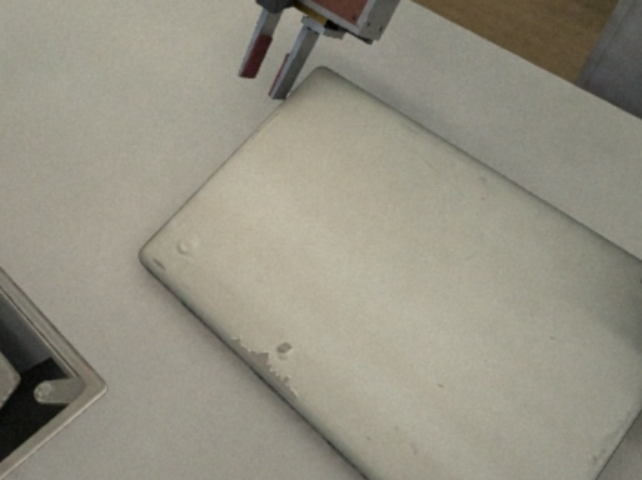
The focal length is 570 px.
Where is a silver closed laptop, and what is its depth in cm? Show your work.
Location: (378, 221)
Endpoints: (254, 130), (604, 467)
Span in the image = sqrt((604 - 254)**2 + (467 - 130)**2) = 486 px
Actual span ~ 36.4 cm
Depth = focal length * actual span / span in the image = 570 * 36.4 / 486 = 42.7 cm
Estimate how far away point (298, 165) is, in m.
0.50
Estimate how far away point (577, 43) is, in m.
2.05
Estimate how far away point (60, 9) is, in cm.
74.9
